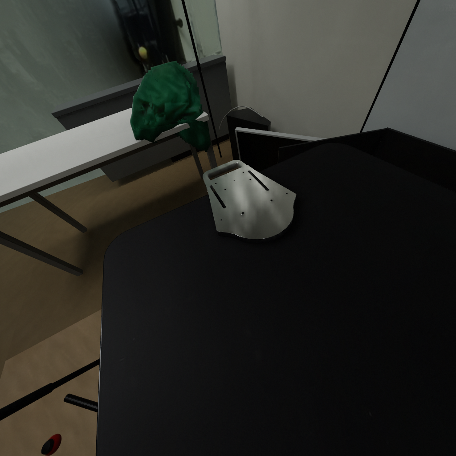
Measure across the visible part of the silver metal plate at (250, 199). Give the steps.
Actual span ≈ 18.3 cm
Opposite edges: (211, 211), (290, 191)
Span in pixels = √((290 - 211)² + (211 - 191)²) = 81 px
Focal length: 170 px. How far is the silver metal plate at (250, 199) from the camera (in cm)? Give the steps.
Distance from the camera = focal length × actual span / span in pixels = 170 × 18.3 / 81 = 38.4 cm
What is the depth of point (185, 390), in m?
0.215
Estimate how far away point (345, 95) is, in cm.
82.8
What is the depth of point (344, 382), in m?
0.195
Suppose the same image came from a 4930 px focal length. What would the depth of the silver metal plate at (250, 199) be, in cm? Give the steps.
Distance from the camera = focal length × actual span / span in pixels = 4930 × 18.3 / 81 = 1113.8 cm
